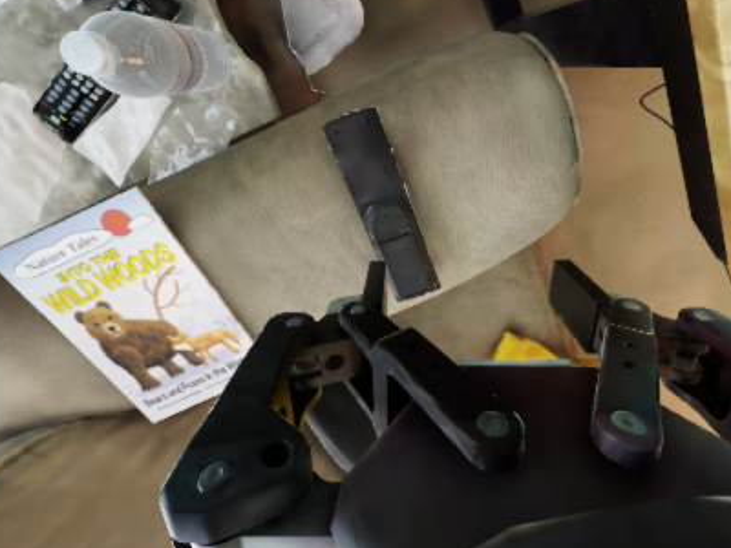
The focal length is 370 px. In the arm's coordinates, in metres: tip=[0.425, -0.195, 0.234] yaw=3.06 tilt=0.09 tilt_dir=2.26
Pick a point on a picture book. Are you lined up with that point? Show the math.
Picture book: at (95, 262)
Spot straight below the gripper: (419, 168)
Error right in the image ≈ -0.303 m
Error up in the image ≈ -0.083 m
Image right, in the arm's axes = (cos(yaw), sin(yaw)) = (cos(3.06), sin(3.06)) = (-0.997, 0.082)
Image up, in the arm's axes = (-sin(yaw), cos(yaw)) = (-0.082, -0.997)
Move = error right * image right + error up * image up = -0.303 * (-0.997, 0.082) + (-0.083) * (-0.082, -0.997) = (0.309, 0.058) m
Target = tip + move = (0.425, -0.195) + (0.309, 0.058) = (0.734, -0.137) m
Distance to move = sqrt(0.309^2 + 0.058^2) = 0.314 m
Lined up (within 0.02 m)? 0.314 >= 0.02, so no
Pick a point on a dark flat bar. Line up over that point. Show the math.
Dark flat bar: at (375, 185)
Spot straight below the gripper: (419, 168)
Error right in the image ≈ -0.041 m
Error up in the image ≈ -0.010 m
Image right, in the arm's axes = (cos(yaw), sin(yaw)) = (cos(3.06), sin(3.06)) = (-0.997, 0.082)
Image up, in the arm's axes = (-sin(yaw), cos(yaw)) = (-0.082, -0.997)
Move = error right * image right + error up * image up = -0.041 * (-0.997, 0.082) + (-0.010) * (-0.082, -0.997) = (0.042, 0.007) m
Target = tip + move = (0.425, -0.195) + (0.042, 0.007) = (0.467, -0.188) m
Distance to move = sqrt(0.042^2 + 0.007^2) = 0.043 m
Lined up before the move (within 0.02 m)? 0.043 >= 0.02, so no
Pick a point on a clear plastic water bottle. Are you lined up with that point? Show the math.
Clear plastic water bottle: at (154, 52)
Spot straight below the gripper: (419, 168)
Error right in the image ≈ -0.202 m
Error up in the image ≈ 0.096 m
Image right, in the arm's axes = (cos(yaw), sin(yaw)) = (cos(3.06), sin(3.06)) = (-0.997, 0.082)
Image up, in the arm's axes = (-sin(yaw), cos(yaw)) = (-0.082, -0.997)
Move = error right * image right + error up * image up = -0.202 * (-0.997, 0.082) + 0.096 * (-0.082, -0.997) = (0.194, -0.112) m
Target = tip + move = (0.425, -0.195) + (0.194, -0.112) = (0.619, -0.307) m
Distance to move = sqrt(0.194^2 + (-0.112)^2) = 0.224 m
Lined up (within 0.02 m)? 0.224 >= 0.02, so no
